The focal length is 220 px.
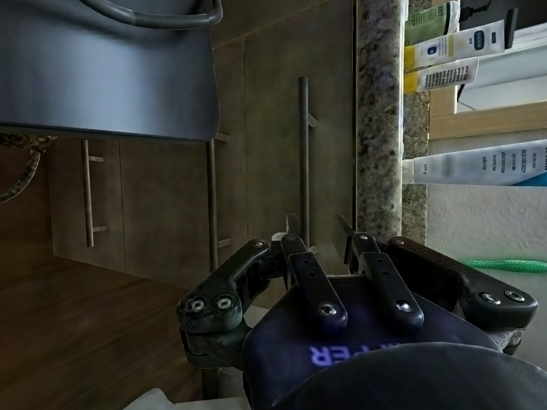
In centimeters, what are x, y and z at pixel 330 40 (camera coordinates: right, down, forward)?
(6.0, -17.2, 23.5)

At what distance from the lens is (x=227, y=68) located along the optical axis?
0.986ft

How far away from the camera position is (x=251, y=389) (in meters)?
0.061

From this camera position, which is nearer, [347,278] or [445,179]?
[347,278]

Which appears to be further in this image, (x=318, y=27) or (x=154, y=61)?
(x=318, y=27)

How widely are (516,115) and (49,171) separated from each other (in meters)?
1.171

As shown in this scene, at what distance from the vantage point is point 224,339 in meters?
0.078

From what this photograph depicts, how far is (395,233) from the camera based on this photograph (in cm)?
18.4

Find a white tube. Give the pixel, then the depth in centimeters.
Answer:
[440,75], 39.1 centimeters

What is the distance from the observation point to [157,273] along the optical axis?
1.282 ft

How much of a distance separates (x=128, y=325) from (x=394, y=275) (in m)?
1.007

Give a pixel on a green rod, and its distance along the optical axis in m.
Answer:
[506, 264], 0.530 m

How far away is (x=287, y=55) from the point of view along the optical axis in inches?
10.17

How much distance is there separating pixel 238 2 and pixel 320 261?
0.337m

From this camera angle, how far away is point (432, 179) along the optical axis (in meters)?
0.312

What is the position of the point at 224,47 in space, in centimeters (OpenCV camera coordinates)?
(-6.5, -21.0, 30.2)

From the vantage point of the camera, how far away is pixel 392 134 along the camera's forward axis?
18.1 cm

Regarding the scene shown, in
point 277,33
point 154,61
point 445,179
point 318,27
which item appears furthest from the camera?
point 445,179

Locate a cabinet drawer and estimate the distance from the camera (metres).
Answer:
[94,216], 0.487 metres

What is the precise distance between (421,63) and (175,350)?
1.290 meters
